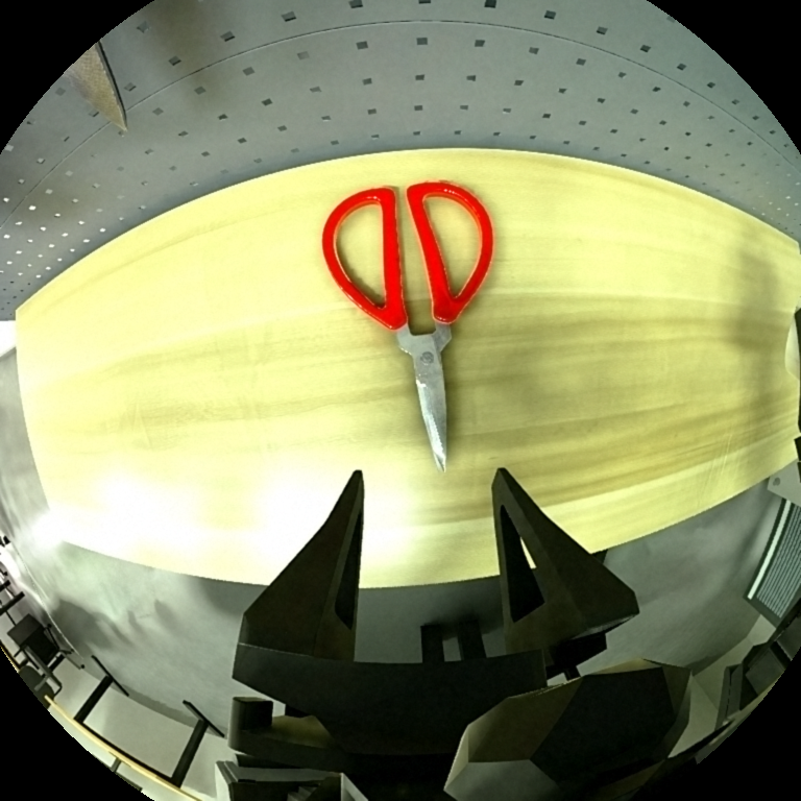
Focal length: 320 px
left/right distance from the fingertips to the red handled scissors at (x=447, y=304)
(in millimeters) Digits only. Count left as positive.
-12
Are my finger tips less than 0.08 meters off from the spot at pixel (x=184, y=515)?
No
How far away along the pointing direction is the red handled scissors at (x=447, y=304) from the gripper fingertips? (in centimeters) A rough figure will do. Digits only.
8
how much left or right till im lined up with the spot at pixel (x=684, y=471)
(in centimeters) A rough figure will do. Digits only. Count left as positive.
-22
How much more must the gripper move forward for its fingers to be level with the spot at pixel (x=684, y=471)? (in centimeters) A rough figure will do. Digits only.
3
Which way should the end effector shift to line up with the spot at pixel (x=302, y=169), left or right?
left
